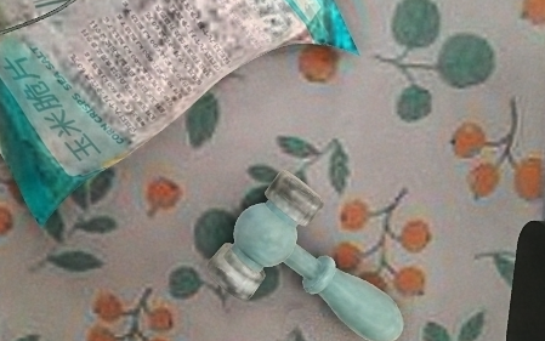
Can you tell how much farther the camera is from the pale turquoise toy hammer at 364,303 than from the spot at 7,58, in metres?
0.063m
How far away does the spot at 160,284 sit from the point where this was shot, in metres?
0.407m
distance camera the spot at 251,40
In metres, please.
0.331m
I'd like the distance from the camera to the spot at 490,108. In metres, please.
0.394m
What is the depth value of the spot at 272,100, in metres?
0.379m
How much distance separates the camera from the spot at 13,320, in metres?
0.404m
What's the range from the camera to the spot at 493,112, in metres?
0.395m
